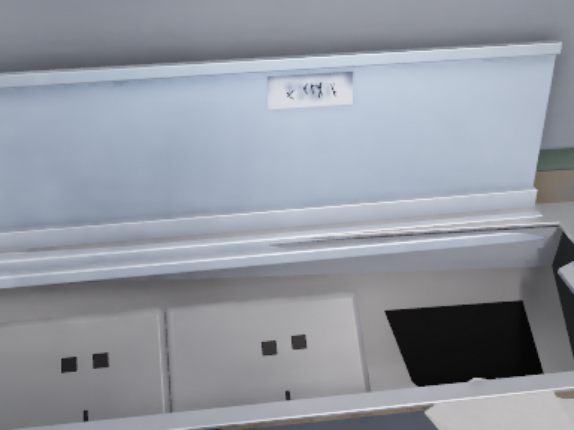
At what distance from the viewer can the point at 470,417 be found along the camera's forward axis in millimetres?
201

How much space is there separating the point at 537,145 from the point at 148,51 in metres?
0.18

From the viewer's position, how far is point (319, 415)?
0.656 ft

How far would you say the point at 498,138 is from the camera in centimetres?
28.5

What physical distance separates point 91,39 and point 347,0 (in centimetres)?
10.3

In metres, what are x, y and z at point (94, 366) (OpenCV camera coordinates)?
(-0.081, 0.064, 0.262)

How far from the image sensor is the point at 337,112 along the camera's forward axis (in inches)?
10.54

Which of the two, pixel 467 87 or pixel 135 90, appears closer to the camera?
pixel 135 90

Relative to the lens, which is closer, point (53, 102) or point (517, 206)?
point (53, 102)

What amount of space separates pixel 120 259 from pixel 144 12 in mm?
102

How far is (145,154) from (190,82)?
3.6cm

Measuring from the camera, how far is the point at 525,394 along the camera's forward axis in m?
0.21

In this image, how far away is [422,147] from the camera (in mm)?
281

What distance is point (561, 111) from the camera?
29.6cm

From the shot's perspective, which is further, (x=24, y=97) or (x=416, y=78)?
(x=416, y=78)

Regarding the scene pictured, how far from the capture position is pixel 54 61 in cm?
25.0

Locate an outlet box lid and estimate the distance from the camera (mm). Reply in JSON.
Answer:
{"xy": [429, 102], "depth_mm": 272}

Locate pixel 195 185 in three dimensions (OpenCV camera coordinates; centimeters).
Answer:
(-4.0, -1.3, 27.2)
